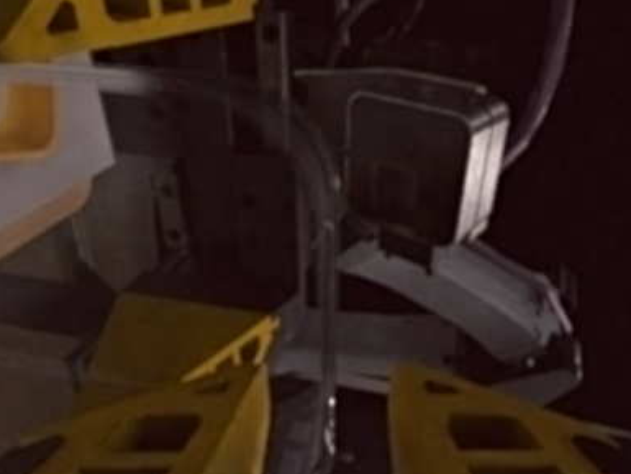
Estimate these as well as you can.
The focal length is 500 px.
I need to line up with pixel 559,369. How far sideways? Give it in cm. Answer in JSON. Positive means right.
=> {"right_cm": 15.3}
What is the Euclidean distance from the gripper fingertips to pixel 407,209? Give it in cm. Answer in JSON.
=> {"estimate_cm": 8.3}
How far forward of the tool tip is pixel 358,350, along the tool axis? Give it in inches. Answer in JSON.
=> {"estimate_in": 11.1}
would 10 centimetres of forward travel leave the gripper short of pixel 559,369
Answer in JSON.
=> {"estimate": true}
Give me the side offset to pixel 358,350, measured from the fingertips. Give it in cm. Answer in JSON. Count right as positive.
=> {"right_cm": 1.0}
